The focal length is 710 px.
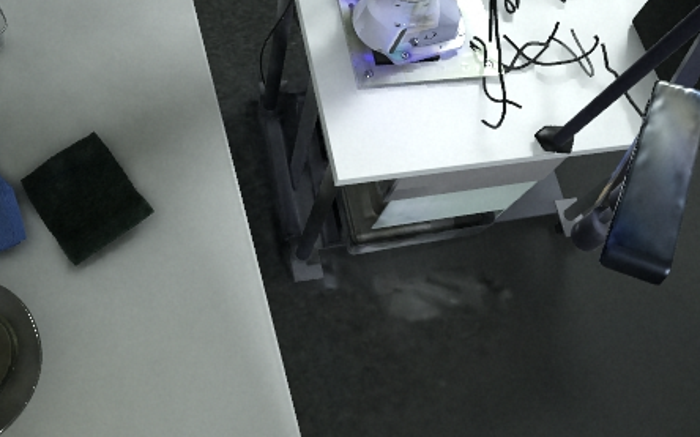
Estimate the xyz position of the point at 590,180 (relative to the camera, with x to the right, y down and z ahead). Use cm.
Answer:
(77.9, -12.2, 223.7)

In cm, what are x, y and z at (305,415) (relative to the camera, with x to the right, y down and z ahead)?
(-11.0, 49.3, 181.3)

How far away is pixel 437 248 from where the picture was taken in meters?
2.048

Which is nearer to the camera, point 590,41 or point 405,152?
point 405,152

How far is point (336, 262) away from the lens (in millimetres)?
1974

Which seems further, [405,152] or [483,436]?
[483,436]

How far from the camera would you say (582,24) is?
1.472 m

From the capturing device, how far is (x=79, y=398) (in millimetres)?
894

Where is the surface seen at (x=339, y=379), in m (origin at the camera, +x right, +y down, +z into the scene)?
(-0.024, 0.416, 1.861)

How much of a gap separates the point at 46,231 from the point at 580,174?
5.660ft

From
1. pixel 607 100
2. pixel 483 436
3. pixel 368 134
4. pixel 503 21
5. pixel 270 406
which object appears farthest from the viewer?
pixel 483 436

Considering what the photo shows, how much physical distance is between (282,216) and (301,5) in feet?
2.294

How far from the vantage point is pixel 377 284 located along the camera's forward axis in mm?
1973

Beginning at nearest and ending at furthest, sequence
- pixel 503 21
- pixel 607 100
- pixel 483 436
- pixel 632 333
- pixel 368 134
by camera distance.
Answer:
pixel 607 100
pixel 368 134
pixel 503 21
pixel 483 436
pixel 632 333

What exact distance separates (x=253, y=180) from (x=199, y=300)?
3.534ft

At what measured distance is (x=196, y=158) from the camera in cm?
103.5

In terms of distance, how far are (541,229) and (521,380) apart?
469mm

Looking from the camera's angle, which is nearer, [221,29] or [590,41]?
[590,41]

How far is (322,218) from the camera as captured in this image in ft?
5.248

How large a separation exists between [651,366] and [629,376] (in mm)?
83

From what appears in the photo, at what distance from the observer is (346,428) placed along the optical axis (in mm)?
1820

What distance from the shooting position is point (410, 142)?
4.233 feet

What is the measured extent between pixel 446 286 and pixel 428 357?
0.211 metres
